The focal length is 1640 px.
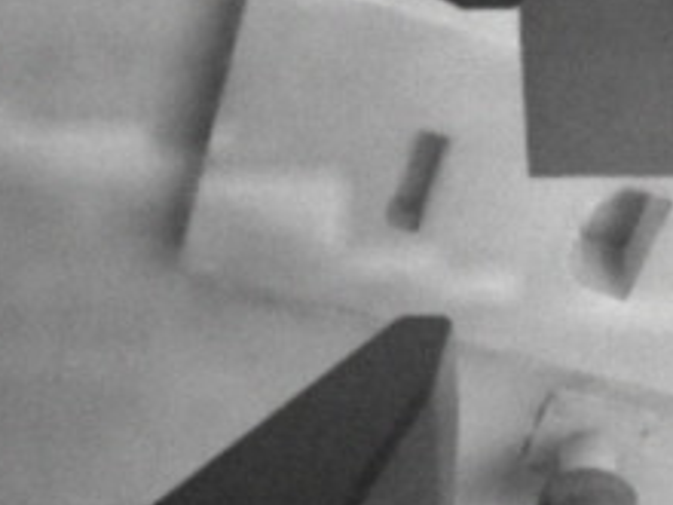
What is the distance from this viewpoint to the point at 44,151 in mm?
227

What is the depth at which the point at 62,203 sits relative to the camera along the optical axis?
0.762 ft

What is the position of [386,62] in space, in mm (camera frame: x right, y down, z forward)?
(6, -23, 200)

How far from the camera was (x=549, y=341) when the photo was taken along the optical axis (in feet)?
0.743

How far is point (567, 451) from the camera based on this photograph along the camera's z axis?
0.803 ft

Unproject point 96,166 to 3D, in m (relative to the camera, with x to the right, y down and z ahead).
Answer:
(-0.032, -0.012, 0.227)

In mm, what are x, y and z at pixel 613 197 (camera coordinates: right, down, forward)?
(38, -7, 223)

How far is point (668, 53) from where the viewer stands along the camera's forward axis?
10.4 centimetres

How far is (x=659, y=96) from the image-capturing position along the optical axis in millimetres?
107

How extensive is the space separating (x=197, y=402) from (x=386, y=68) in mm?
75

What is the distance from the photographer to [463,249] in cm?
21.8

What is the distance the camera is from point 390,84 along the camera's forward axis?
20.2 centimetres

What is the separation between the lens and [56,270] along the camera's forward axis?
0.789 ft
